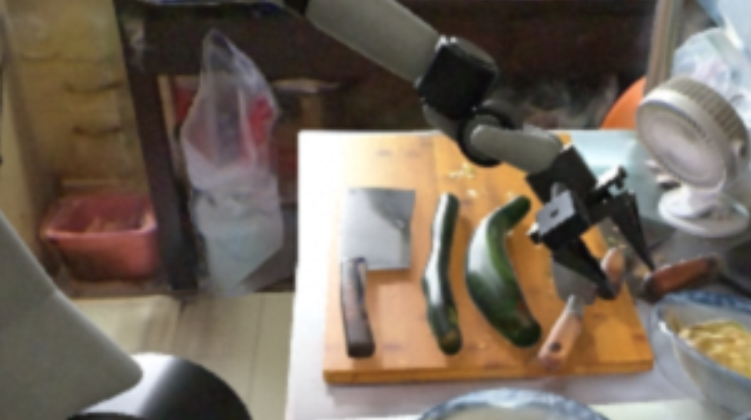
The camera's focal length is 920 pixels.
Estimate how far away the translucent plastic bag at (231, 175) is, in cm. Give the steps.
Physical size ≈ 56.2 cm
Edge pixels: (225, 40), (236, 284)
Size in the image = √((236 − 225)² + (284 − 40)²) = 244 px
Depth = focal length × physical size / size in the image = 920 × 56.2 / 244 = 211.9 cm
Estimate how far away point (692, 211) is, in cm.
118.0
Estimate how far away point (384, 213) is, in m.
1.128
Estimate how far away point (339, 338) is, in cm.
94.8
